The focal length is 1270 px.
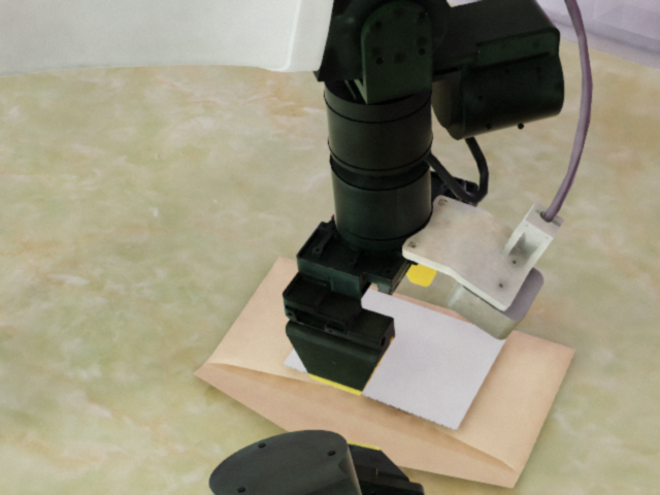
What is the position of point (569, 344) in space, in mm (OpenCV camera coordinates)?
(159, 65, 846)

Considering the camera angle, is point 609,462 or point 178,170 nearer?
point 609,462

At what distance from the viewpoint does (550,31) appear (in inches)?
26.39

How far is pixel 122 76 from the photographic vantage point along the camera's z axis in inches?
42.19

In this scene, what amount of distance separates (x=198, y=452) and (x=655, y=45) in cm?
54.9

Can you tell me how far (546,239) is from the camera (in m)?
0.714

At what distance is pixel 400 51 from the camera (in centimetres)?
62.2

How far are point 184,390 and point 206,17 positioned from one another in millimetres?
317

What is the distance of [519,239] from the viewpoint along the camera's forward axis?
0.724 meters

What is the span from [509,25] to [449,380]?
25.0 cm

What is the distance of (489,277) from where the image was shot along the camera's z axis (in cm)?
71.1

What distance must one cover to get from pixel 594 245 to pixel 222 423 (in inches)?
11.68

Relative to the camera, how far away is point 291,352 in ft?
2.753

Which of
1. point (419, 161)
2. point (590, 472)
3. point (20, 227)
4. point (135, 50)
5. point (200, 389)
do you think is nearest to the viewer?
point (135, 50)

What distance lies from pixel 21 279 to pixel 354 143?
1.109ft

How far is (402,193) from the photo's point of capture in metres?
0.702

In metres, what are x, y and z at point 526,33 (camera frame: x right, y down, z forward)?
(0.103, -0.112, 0.666)

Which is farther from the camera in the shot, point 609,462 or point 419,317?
point 419,317

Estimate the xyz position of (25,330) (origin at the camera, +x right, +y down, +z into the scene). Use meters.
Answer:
(-0.210, 0.057, 0.877)

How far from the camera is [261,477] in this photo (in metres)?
0.484

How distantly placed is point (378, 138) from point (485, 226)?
97 mm

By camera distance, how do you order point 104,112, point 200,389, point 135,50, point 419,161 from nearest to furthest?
point 135,50 → point 419,161 → point 200,389 → point 104,112

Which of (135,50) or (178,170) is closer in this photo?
(135,50)
